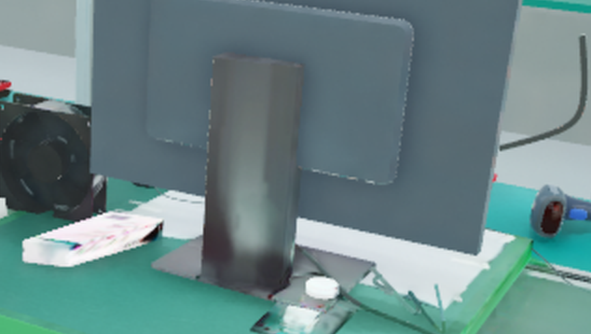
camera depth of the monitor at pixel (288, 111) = 117 cm
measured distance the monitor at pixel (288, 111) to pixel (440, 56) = 16 cm
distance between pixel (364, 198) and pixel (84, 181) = 40 cm
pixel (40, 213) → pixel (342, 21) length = 50 cm
